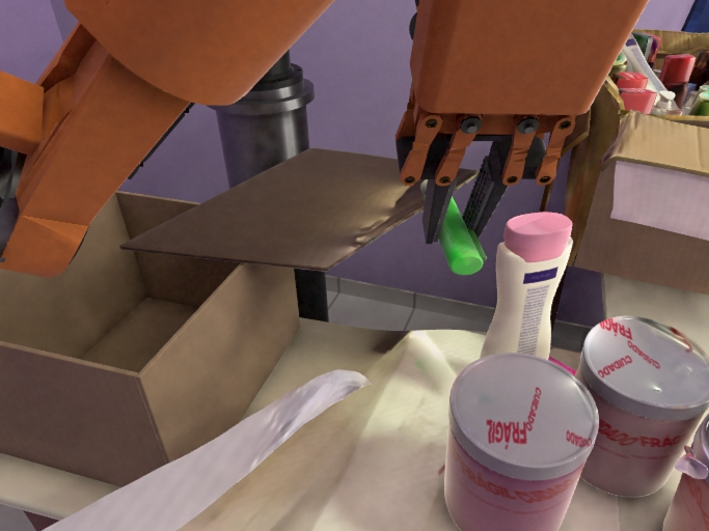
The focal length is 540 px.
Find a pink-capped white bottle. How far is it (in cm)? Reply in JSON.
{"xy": [529, 234], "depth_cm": 40.7}
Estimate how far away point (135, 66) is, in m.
0.138
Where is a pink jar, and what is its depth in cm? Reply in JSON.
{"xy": [525, 419], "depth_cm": 35.4}
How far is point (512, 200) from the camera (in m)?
1.866
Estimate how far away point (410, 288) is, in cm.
220.8
